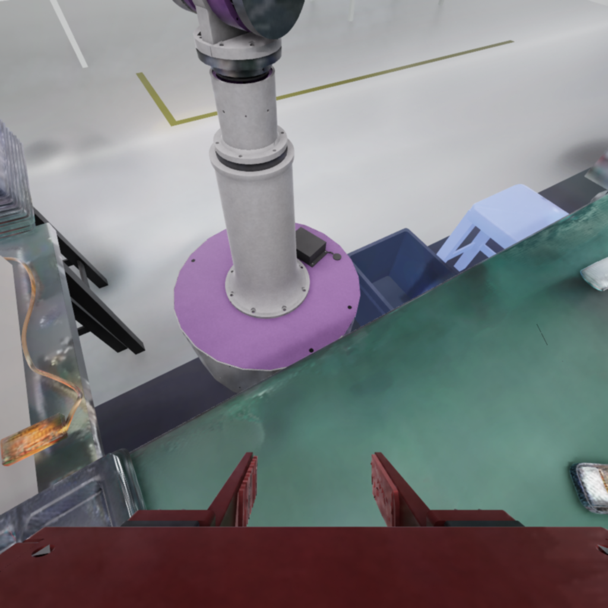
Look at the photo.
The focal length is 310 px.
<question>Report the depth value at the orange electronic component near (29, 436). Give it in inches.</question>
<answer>14.8 inches</answer>
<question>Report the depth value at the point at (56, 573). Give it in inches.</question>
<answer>2.7 inches</answer>
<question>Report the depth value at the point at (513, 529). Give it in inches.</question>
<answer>3.3 inches</answer>
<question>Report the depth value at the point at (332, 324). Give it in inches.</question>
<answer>33.7 inches</answer>
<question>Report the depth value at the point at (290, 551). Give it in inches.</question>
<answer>3.0 inches</answer>
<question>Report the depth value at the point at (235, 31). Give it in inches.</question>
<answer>16.6 inches</answer>
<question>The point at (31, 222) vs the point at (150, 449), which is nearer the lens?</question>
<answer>The point at (150, 449)</answer>
